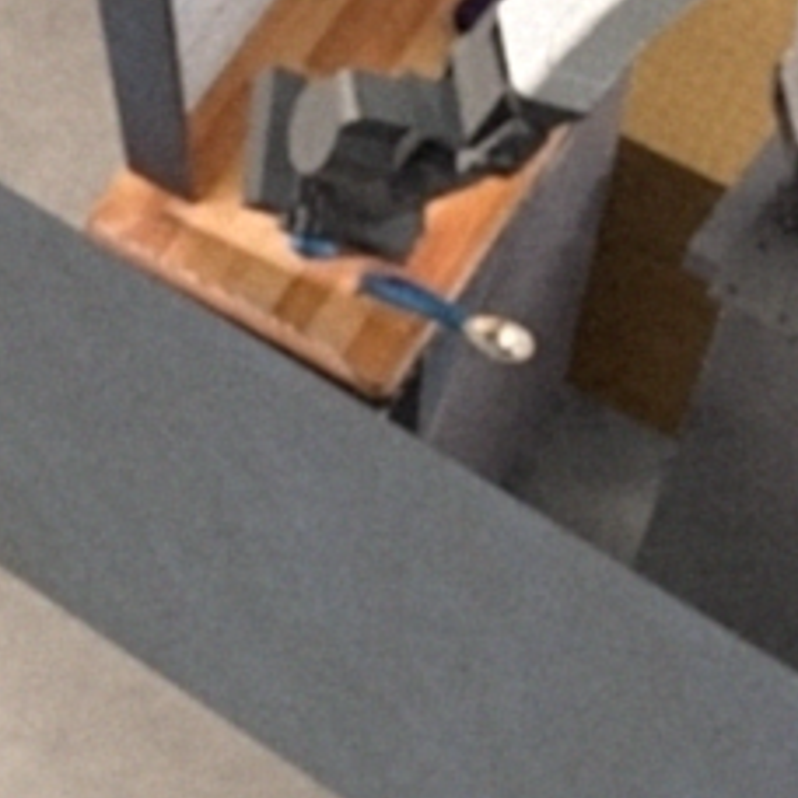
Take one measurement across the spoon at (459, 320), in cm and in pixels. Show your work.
Real size ≈ 13.2 cm
Edge pixels: (360, 273), (529, 353)
Apparent size = √((529 - 360)² + (353 - 273)²) = 187 px
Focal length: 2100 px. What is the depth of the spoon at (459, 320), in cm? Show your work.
Distance from the camera = focal length × real size / apparent size = 2100 × 13.2 / 187 = 148.2 cm
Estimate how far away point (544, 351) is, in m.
2.059
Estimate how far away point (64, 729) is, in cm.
216.7
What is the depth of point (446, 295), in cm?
151.3
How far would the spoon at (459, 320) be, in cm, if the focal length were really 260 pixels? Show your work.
Distance from the camera = focal length × real size / apparent size = 260 × 13.2 / 187 = 18.4 cm
